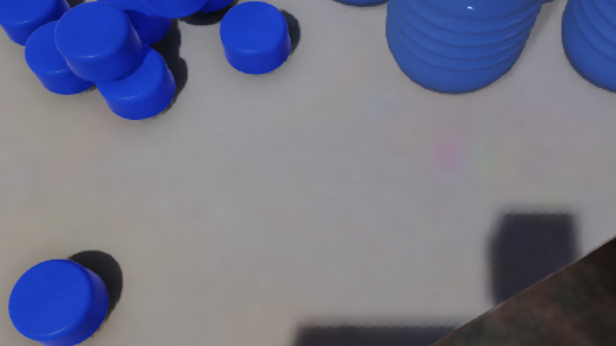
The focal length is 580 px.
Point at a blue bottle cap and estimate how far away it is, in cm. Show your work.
Pixel: (63, 311)
Opposite edges: (17, 282), (100, 324)
Apparent size = sqrt((100 - 17)^2 + (324 - 282)^2) = 93 px
True size ≈ 3.0 cm
Distance = focal length * true size / apparent size = 580 * 3.0 / 93 = 18.7 cm
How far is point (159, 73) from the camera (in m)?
0.228
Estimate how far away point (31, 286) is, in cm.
19.4
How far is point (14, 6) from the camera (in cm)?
24.1
